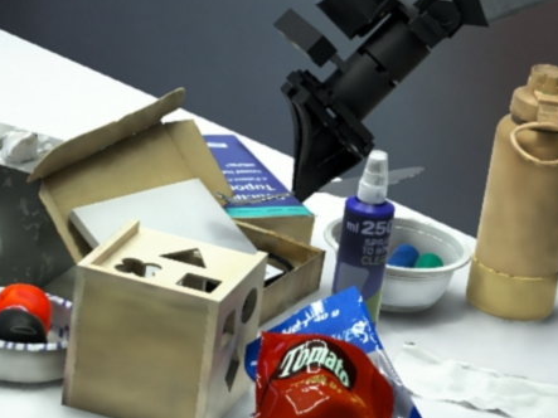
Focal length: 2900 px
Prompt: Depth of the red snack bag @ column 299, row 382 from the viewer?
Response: Around 8.6 feet.

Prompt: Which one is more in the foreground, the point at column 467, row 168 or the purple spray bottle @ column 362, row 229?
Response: The purple spray bottle @ column 362, row 229 is in front.

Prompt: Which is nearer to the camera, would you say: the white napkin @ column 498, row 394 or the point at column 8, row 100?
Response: The white napkin @ column 498, row 394 is nearer the lens.

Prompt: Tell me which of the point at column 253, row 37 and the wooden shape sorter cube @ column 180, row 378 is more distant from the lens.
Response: Probably the point at column 253, row 37.

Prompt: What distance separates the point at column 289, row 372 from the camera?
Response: Somewhere near 8.6 feet.

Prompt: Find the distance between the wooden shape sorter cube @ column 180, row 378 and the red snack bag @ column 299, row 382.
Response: They're about 0.4 feet apart.

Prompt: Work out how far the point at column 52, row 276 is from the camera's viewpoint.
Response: Depth: 9.7 feet.

